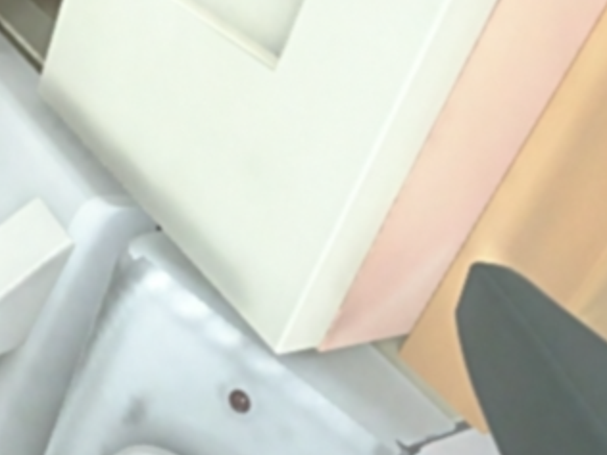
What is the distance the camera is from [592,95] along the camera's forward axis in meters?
0.22

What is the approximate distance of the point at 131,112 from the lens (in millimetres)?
253

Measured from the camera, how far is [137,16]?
9.79 inches

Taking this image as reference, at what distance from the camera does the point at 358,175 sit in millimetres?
193

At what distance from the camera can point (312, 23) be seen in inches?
7.83

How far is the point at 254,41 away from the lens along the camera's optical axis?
0.23 m

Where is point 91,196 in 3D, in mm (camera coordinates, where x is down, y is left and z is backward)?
(-10, 74, -264)

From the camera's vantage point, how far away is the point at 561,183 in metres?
0.23

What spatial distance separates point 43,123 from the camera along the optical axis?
295mm

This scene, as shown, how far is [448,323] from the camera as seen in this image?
251mm
